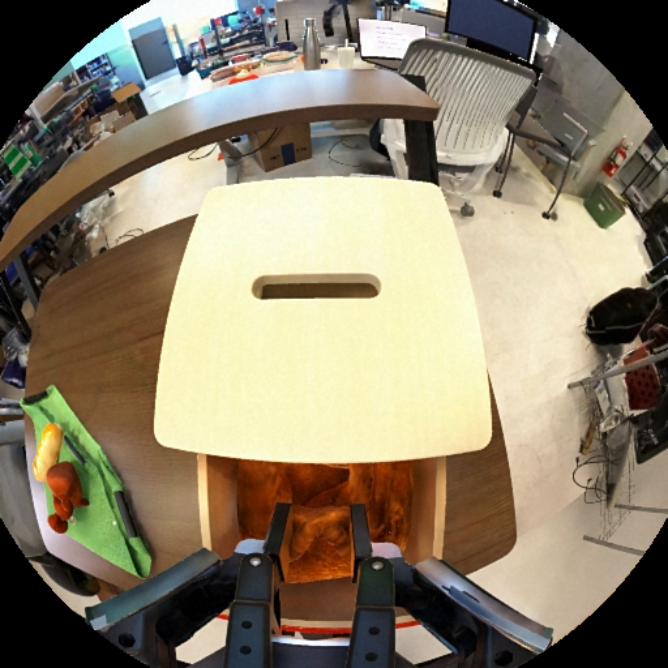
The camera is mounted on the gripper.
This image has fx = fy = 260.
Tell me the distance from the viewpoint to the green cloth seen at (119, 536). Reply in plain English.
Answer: Approximately 14 centimetres.
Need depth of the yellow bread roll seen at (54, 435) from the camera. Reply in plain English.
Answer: 16 centimetres, roughly.
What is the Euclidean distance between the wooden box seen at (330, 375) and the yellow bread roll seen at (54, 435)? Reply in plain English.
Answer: ~34 centimetres
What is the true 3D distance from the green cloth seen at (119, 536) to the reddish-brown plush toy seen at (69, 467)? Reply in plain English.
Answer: Just about 9 centimetres.
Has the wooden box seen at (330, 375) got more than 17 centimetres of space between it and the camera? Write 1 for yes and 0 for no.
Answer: 0
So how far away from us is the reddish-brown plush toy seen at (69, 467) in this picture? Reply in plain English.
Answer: Somewhere near 15 centimetres.
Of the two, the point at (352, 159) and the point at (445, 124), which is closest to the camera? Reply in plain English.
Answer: The point at (445, 124) is the nearer one.
